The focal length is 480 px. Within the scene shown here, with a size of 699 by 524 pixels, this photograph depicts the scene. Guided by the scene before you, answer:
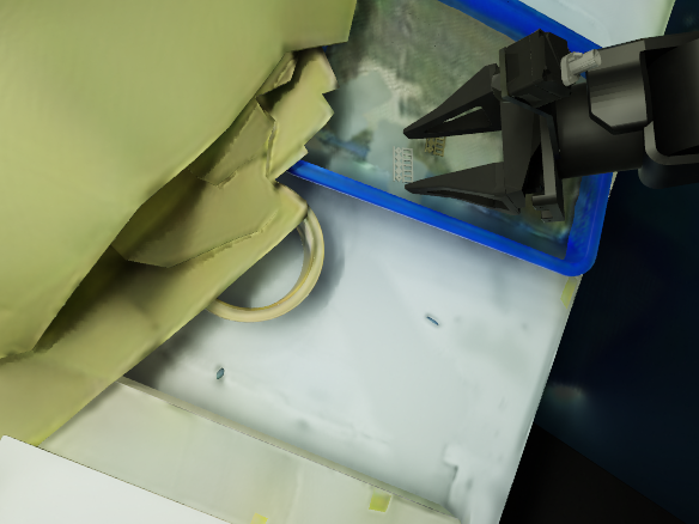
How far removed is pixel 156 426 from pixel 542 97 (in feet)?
0.916

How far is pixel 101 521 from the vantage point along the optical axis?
27.2 centimetres

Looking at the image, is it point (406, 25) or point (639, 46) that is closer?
point (639, 46)

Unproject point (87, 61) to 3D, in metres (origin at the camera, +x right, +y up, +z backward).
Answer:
(-0.140, 0.107, -0.252)

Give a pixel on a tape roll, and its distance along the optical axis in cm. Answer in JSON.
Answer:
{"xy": [217, 308], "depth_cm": 30.4}

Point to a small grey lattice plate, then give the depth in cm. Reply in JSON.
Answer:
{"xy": [397, 165], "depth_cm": 36.8}

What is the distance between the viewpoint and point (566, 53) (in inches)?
8.72

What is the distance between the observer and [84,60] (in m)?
0.252

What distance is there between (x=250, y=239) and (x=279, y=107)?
0.301 ft

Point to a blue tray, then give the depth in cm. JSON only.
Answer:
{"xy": [575, 263], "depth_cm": 38.2}

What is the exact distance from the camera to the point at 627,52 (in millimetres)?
265

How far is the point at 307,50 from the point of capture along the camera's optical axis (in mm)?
331

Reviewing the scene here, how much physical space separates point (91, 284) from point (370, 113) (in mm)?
230

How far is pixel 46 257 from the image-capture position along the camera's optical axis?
250 millimetres

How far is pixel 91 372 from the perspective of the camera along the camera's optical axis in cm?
28.0

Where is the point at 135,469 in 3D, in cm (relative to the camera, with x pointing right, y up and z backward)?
(-12.5, -12.1, -28.2)

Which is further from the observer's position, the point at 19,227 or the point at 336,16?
the point at 336,16

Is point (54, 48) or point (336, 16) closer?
point (54, 48)

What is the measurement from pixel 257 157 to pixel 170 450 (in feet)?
0.614

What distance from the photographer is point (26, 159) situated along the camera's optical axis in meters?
0.239

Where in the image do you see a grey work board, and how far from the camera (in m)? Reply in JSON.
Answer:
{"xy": [308, 493], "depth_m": 0.307}
